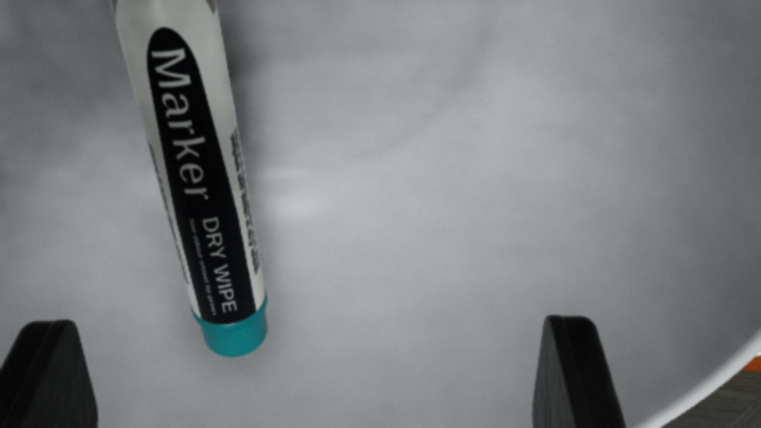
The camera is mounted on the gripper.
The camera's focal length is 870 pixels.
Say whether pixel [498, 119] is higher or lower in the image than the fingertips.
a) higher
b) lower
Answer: a)
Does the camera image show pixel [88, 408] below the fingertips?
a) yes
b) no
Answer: a)
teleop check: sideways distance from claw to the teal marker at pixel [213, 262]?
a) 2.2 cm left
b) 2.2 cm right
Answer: a)
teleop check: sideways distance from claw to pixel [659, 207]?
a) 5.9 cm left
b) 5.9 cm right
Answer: b)
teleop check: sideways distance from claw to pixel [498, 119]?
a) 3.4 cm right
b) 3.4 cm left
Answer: a)
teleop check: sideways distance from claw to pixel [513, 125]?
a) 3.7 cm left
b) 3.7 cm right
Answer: b)
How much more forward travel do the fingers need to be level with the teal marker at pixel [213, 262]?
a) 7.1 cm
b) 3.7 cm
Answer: b)
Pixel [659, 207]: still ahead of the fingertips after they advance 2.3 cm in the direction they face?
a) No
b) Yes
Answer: b)
